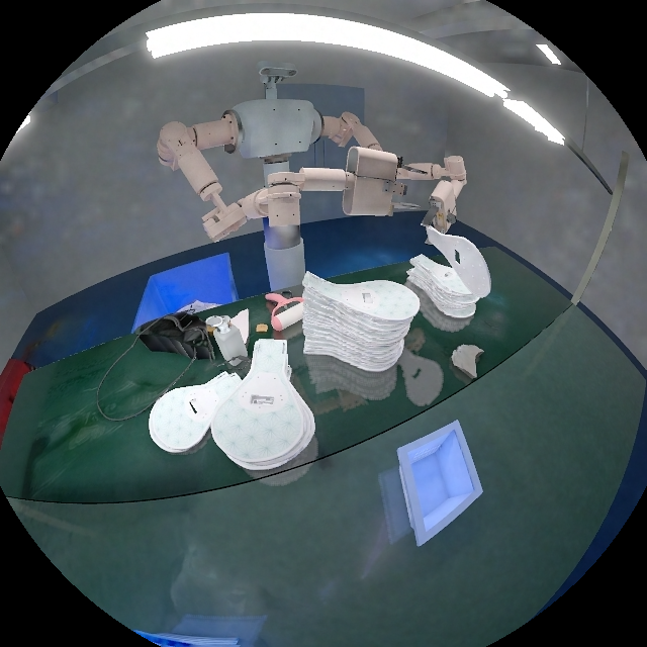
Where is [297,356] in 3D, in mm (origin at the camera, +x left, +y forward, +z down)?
(69, 662, 88)

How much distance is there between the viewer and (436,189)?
2.062 feet

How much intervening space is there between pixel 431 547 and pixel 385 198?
0.710 meters

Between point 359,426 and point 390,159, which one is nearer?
point 390,159

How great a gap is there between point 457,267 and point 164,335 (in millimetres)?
836

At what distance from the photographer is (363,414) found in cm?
52.9

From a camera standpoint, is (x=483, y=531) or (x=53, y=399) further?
(x=53, y=399)

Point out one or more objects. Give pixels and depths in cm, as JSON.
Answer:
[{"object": "small blue basket", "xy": [435, 457], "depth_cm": 43.3}, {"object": "black bag", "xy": [176, 330], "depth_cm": 62.2}]

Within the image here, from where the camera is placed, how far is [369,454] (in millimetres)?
458

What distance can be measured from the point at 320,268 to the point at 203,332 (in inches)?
76.95

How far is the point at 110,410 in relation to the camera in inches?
19.72

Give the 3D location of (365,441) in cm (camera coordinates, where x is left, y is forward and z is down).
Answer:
(-9.1, 49.3, 25.5)

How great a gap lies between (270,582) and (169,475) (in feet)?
1.010

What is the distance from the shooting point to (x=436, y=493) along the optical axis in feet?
1.227

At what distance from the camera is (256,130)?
627 millimetres

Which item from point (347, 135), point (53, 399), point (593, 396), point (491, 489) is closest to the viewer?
point (491, 489)

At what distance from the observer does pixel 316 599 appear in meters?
0.236

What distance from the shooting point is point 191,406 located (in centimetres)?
53.9
